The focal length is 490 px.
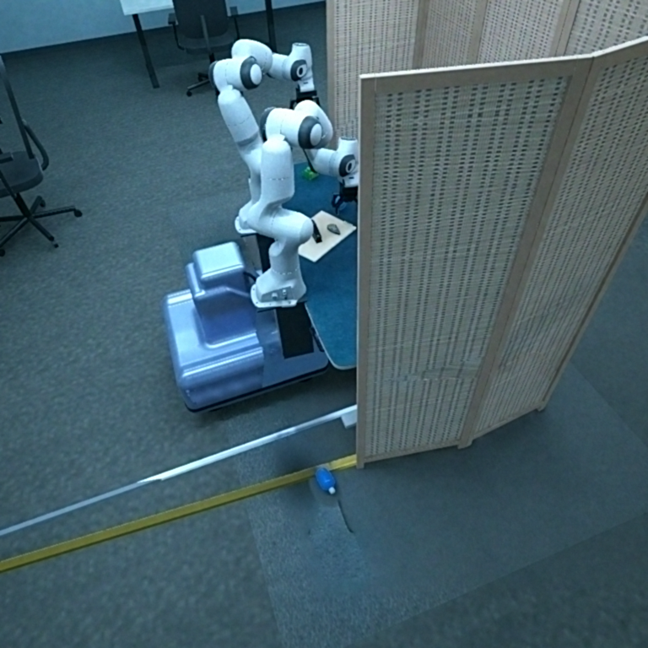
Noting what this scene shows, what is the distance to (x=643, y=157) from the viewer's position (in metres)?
1.36

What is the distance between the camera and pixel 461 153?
3.720 ft

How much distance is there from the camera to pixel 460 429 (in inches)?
85.28

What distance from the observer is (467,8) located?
6.678 ft

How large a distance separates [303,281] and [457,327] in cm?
71.0

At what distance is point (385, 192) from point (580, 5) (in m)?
0.97

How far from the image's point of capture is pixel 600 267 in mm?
1697

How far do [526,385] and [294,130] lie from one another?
1.44 metres

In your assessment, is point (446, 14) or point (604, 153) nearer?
point (604, 153)

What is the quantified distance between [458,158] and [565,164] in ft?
0.91

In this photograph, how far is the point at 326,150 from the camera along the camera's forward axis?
1.96 meters

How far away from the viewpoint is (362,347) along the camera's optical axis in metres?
1.60

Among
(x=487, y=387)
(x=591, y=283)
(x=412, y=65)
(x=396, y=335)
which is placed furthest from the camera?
(x=412, y=65)

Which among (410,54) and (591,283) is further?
(410,54)

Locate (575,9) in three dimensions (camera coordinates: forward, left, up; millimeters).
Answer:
(1518, -779, 972)

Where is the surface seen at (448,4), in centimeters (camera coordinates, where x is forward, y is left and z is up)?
(215.6, -54.7, 140.3)

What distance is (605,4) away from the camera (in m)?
1.44
